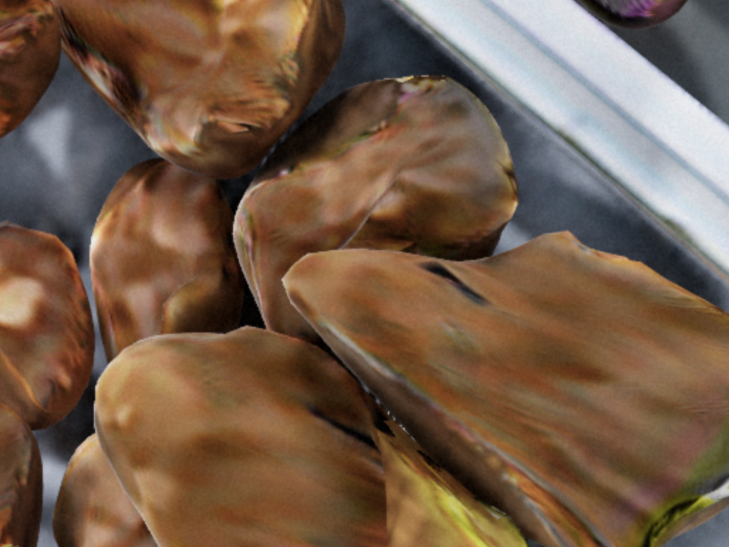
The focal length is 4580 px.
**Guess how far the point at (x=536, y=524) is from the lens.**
38.4 inches

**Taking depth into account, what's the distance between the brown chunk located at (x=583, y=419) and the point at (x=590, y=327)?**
0.8 inches

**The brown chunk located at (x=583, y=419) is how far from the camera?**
37.8 inches

